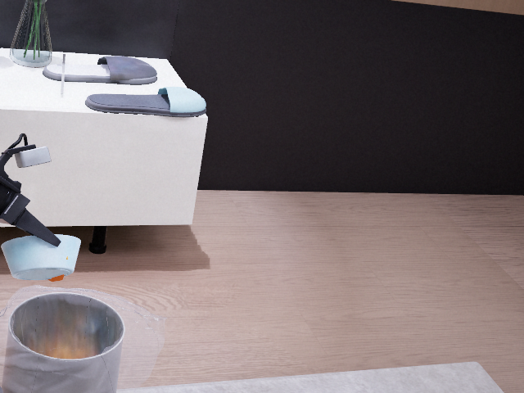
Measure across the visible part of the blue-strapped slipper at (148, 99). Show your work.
True size ≈ 27.1 cm
Edges: (87, 96), (205, 103)
Size in the image = √((205 − 87)² + (103 − 96)²) = 118 px
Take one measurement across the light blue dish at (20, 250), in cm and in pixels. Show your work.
True size ≈ 10.4 cm
Edges: (5, 258), (77, 256)
Size in the image = √((77 − 5)² + (258 − 256)²) = 72 px
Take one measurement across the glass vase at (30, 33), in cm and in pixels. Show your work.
True size ≈ 8.2 cm
Edges: (14, 33), (49, 33)
Size in the image = 49 − 14 = 35 px
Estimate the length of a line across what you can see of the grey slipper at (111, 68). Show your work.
True size ≈ 26.2 cm
Edges: (44, 76), (149, 64)
Size in the image = √((149 − 44)² + (76 − 64)²) = 106 px
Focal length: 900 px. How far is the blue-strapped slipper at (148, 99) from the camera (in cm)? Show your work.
Distance from the camera = focal length × true size / size in the image = 900 × 27.1 / 118 = 206.7 cm
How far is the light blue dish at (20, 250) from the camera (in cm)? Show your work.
Distance from the camera = focal length × true size / size in the image = 900 × 10.4 / 72 = 130.0 cm
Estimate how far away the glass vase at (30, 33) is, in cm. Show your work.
Distance from the camera = focal length × true size / size in the image = 900 × 8.2 / 35 = 210.9 cm
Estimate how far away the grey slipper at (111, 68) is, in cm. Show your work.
Distance from the camera = focal length × true size / size in the image = 900 × 26.2 / 106 = 222.5 cm
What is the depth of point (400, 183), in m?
2.905
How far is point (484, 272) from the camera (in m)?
2.548
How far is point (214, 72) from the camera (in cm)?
249.0
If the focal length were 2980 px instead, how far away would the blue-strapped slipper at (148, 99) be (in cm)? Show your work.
Distance from the camera = focal length × true size / size in the image = 2980 × 27.1 / 118 = 684.4 cm
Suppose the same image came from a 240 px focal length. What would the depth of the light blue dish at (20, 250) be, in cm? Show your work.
Distance from the camera = focal length × true size / size in the image = 240 × 10.4 / 72 = 34.7 cm
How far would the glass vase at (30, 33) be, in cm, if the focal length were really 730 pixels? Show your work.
Distance from the camera = focal length × true size / size in the image = 730 × 8.2 / 35 = 171.0 cm
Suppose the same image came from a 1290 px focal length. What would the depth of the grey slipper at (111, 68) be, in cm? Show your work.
Distance from the camera = focal length × true size / size in the image = 1290 × 26.2 / 106 = 318.8 cm
